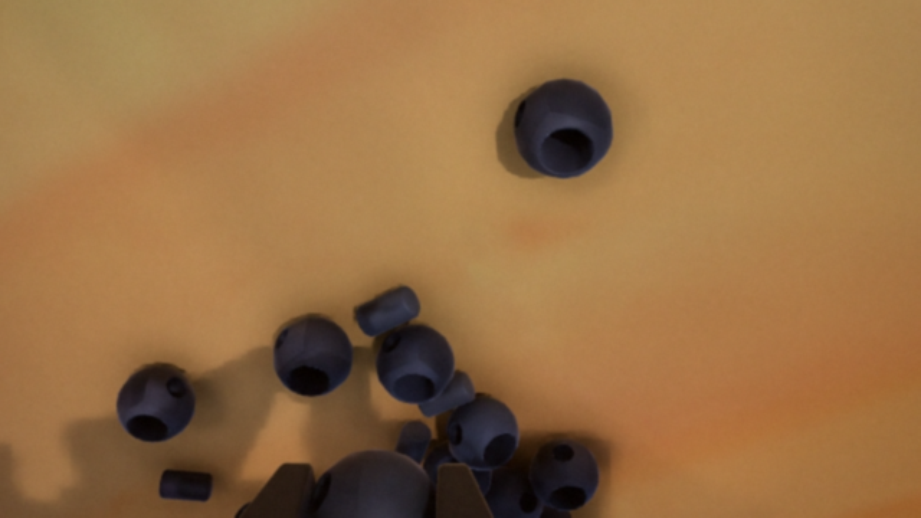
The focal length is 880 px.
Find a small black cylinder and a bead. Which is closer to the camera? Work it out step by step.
Small black cylinder: pixel (187, 491), depth ≈ 23.6 cm
Bead: pixel (308, 359), depth ≈ 18.9 cm
Depths: 18.9 < 23.6
Answer: bead
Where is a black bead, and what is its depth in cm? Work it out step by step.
Pixel: (544, 120)
Opposite edges: (523, 158), (602, 99)
Size in pixels = √((602 - 523)² + (158 - 99)²) = 99 px
True size ≈ 1.7 cm
Depth = focal length × true size / size in pixels = 880 × 1.7 / 99 = 15.1 cm
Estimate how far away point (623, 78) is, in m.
0.162
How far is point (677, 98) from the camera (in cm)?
16.5
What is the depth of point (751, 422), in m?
0.225
